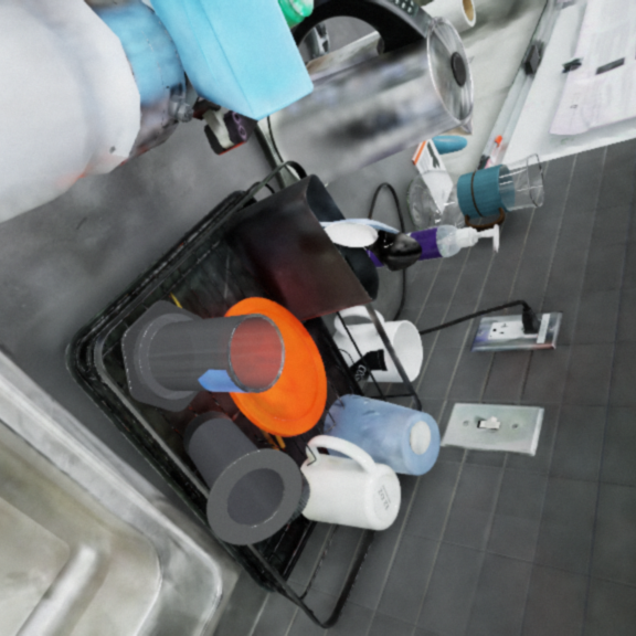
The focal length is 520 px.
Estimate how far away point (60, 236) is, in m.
0.479
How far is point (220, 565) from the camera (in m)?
0.580
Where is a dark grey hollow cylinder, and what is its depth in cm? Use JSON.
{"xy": [197, 352], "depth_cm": 41.2}
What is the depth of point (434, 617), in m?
0.519
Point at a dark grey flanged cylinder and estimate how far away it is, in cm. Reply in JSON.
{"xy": [256, 487], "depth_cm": 46.3}
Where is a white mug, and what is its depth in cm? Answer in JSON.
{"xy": [343, 497], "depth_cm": 56.9}
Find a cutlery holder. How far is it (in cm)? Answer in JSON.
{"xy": [315, 268], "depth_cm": 55.0}
